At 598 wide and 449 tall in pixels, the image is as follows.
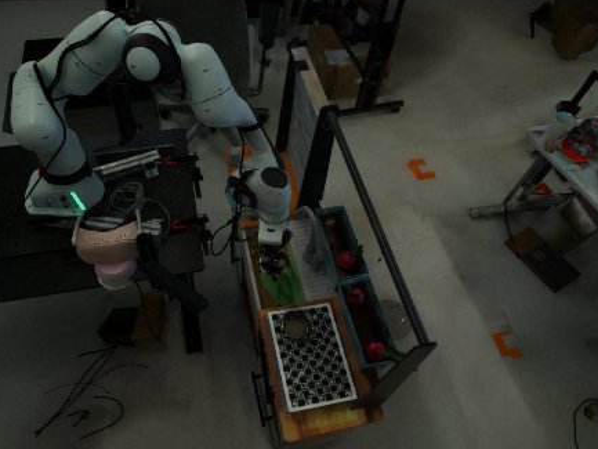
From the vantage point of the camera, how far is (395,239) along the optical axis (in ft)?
7.64

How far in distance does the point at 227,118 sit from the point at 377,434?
139.0cm

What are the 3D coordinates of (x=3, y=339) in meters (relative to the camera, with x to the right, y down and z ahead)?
(-1.256, 0.487, 1.829)

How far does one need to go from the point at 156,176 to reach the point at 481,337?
158.4cm

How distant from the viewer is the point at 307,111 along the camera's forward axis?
145.3cm

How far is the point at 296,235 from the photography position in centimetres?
159.3

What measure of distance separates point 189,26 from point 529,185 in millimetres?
1767

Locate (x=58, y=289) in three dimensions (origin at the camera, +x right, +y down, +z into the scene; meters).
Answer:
(-0.679, 0.184, 1.228)

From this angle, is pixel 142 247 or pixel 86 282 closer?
pixel 142 247

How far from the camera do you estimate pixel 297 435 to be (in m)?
1.22

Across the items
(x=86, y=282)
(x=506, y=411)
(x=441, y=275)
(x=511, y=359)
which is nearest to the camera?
(x=86, y=282)

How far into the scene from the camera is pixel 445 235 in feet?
7.80

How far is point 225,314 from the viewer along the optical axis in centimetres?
199.8

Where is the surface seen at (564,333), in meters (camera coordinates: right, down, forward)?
(1.231, 0.510, 2.116)

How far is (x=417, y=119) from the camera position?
2.88 meters

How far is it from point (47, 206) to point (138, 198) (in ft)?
0.84

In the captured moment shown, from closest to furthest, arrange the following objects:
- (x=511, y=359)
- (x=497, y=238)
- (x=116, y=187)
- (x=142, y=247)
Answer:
1. (x=142, y=247)
2. (x=116, y=187)
3. (x=511, y=359)
4. (x=497, y=238)

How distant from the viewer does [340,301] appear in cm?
136.2

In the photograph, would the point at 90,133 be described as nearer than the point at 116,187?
No

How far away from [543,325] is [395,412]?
2.821 ft

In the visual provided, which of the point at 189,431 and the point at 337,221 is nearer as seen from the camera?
the point at 337,221

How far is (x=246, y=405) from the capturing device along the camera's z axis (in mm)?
1781

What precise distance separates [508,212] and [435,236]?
0.45 metres
